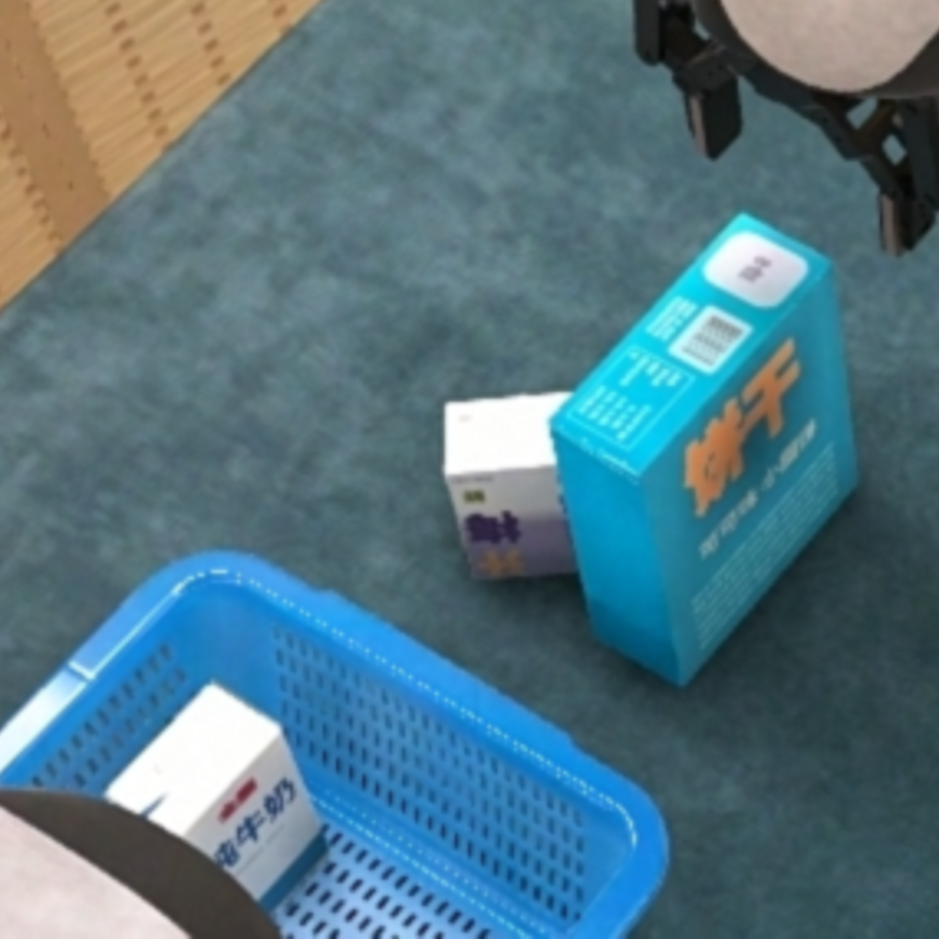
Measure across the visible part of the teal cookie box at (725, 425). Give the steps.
Real size ~ 17.2 cm
Endpoints: (583, 591), (836, 296)
Size in pixels = sqrt((836 - 583)**2 + (591 - 296)**2) = 389 px
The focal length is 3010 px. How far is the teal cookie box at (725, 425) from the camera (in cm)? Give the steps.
Distance = focal length * real size / size in pixels = 3010 * 17.2 / 389 = 133.1 cm
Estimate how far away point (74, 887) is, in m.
0.65
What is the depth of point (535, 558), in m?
1.37
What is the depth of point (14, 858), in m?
0.65
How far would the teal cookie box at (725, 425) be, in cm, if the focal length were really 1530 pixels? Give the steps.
Distance = focal length * real size / size in pixels = 1530 * 17.2 / 389 = 67.7 cm
